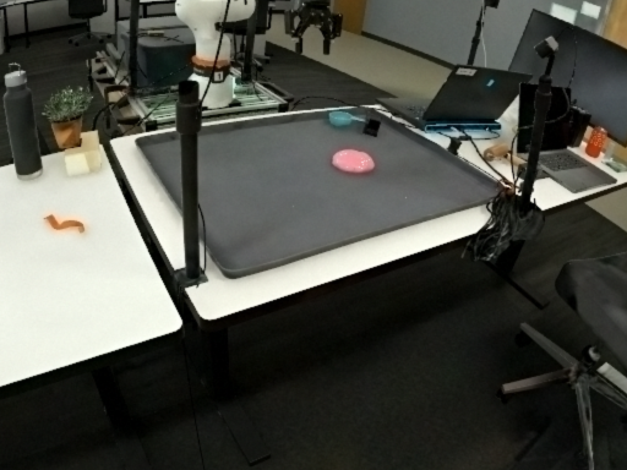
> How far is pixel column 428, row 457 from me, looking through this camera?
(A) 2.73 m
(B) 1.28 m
B
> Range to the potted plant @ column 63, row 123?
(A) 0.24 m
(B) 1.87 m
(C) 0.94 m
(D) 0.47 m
C
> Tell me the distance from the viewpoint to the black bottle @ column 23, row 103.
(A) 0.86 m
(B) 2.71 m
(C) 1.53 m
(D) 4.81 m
A
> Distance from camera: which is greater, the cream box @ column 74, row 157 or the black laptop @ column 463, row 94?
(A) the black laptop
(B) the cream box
A
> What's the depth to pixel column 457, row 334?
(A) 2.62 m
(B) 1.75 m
B
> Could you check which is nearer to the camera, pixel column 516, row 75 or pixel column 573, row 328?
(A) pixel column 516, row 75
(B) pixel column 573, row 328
A
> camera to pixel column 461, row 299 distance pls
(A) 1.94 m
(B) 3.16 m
A
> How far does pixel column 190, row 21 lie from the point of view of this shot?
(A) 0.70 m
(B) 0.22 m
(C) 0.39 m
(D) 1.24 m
D
